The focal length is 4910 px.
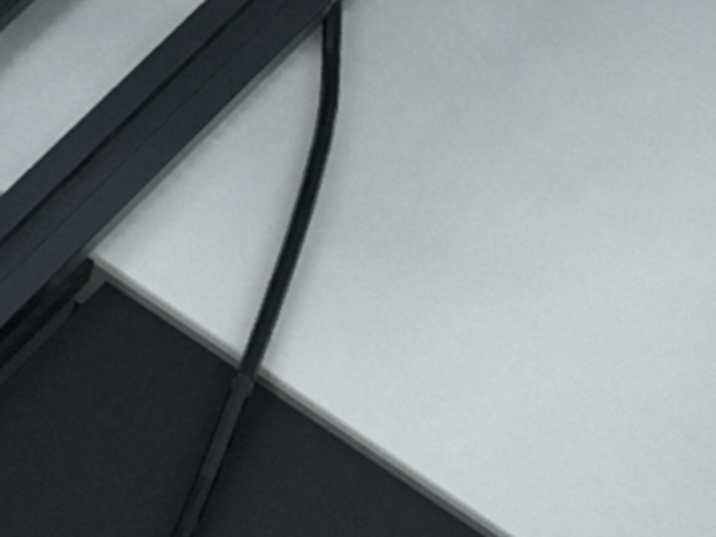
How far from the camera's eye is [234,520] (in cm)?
145.9

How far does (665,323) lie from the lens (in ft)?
5.063

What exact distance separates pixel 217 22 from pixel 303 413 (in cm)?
14.0

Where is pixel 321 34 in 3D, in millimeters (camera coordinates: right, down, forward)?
(-12, -75, 1585)

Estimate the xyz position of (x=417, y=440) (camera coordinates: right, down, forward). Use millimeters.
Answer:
(18, 52, 1487)

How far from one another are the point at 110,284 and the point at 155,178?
0.116 ft

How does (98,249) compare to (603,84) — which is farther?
(603,84)

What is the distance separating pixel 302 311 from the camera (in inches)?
59.37

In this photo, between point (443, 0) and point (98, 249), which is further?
point (443, 0)

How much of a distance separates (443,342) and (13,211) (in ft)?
0.460

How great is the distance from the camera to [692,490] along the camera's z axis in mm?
1502

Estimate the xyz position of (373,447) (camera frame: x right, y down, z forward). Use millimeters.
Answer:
(5, 54, 1484)

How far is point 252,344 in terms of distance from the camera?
1.486 metres

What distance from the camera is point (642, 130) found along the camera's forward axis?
159.5cm

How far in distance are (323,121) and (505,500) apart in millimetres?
148

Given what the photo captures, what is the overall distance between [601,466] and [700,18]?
0.202 meters

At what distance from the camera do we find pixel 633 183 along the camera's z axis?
1.579m

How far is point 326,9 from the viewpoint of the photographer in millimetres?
1575

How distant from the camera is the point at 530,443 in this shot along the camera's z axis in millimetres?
1497

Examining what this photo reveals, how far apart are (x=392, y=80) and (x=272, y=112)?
46 millimetres
